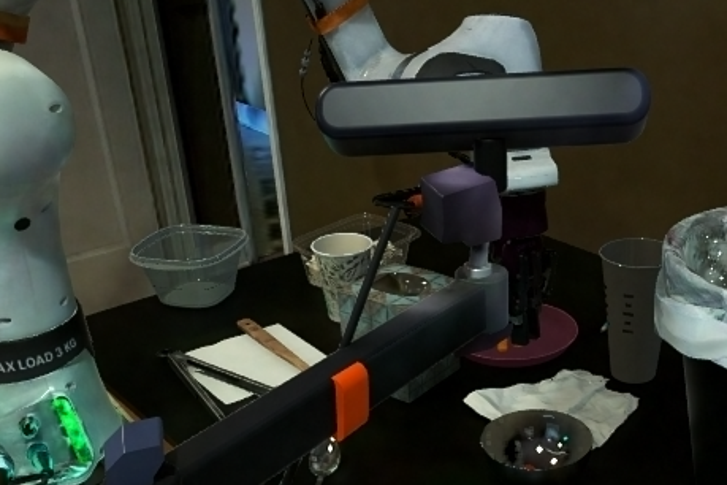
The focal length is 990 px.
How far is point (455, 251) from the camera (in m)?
1.712
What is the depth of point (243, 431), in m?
0.409
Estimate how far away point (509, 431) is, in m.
1.124
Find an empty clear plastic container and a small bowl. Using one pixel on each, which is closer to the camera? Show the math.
Empty clear plastic container: pixel (189, 252), depth ~ 160.1 cm
Small bowl: pixel (561, 430), depth ~ 112.3 cm
Depths: 112.3 < 160.1
Answer: small bowl
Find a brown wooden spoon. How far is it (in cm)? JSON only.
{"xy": [287, 355], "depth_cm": 135.5}
